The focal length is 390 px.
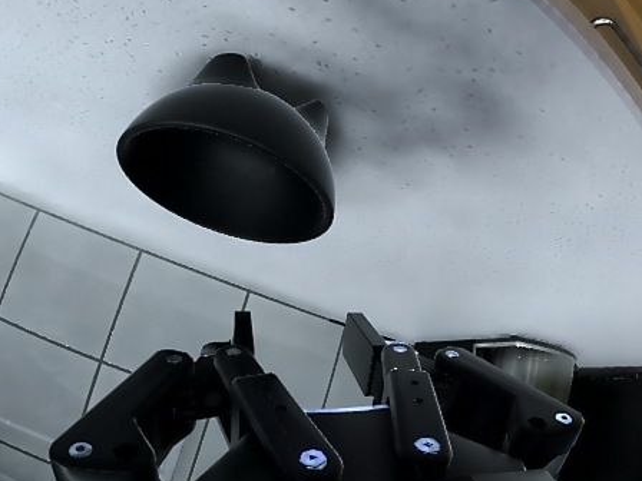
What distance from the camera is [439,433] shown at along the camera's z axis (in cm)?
7.9

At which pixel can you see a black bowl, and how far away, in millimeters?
[215,163], 249 millimeters

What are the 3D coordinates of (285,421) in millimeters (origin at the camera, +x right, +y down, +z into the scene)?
(-7, 40, 79)

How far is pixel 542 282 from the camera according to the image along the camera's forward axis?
0.345m

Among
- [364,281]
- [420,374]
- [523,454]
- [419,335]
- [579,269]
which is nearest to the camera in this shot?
[523,454]

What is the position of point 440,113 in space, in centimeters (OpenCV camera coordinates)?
(6.4, -6.6, 19.4)

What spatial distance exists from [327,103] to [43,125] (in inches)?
10.50

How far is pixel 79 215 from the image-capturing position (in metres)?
0.525

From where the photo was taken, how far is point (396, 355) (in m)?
0.125

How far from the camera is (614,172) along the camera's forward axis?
7.31 inches

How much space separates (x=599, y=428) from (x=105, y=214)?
0.875m

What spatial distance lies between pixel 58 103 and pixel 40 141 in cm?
9.8

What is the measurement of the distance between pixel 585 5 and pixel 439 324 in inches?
18.42

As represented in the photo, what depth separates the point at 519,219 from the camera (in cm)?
26.3

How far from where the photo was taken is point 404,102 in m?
0.194

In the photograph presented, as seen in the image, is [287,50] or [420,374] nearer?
[420,374]

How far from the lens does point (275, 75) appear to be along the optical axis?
0.196 meters
